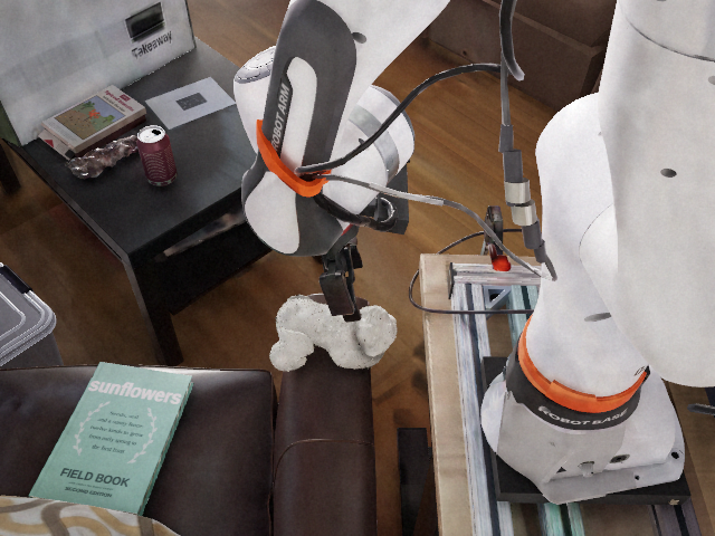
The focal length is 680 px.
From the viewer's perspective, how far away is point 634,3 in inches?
13.91

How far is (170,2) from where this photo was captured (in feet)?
5.49

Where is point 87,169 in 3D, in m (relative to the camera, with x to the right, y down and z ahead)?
(-0.578, -0.212, 1.463)

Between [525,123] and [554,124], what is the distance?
189.8 cm

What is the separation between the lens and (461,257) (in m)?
1.00

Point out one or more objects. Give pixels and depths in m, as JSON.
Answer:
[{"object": "white stuffed toy", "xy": [296, 329], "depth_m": 0.936}, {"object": "crumpled packet", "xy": [87, 163], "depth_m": 1.465}, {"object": "white paper card", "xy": [189, 104], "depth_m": 1.653}, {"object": "red soda can", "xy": [150, 155], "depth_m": 1.396}, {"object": "green book", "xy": [105, 428], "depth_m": 1.051}]

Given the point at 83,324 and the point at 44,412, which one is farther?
the point at 83,324

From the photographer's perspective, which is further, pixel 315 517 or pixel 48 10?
pixel 48 10

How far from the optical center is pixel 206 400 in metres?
1.13

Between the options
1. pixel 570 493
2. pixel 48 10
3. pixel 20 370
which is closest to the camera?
pixel 570 493

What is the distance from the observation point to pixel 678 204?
1.334ft

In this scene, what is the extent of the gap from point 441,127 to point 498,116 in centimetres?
21.4

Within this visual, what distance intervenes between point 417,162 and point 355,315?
4.769 feet

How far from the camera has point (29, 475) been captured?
3.360 ft

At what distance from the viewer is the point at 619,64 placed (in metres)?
0.38

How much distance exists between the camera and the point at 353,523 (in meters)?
0.84

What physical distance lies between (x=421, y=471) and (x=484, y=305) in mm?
640

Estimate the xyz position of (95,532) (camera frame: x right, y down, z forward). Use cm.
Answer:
(-33.6, 33.9, 87.5)
